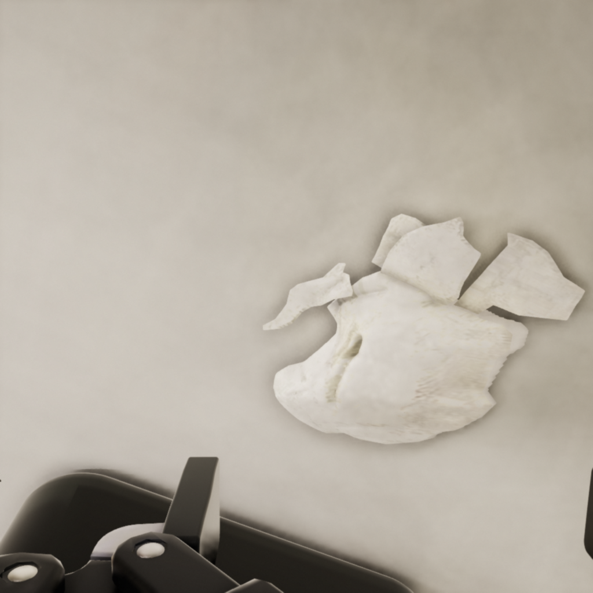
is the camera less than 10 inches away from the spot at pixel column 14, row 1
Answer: yes
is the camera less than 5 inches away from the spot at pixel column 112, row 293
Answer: no
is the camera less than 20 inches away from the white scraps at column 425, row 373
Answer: yes
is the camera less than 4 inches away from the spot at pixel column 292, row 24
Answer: no
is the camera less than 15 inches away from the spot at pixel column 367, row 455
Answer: yes
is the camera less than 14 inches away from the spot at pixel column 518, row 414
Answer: yes
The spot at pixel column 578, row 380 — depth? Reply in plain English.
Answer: The image puts the spot at pixel column 578, row 380 at a depth of 9.3 inches.
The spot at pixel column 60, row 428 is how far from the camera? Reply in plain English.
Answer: The z-distance from the camera to the spot at pixel column 60, row 428 is 9.5 inches.
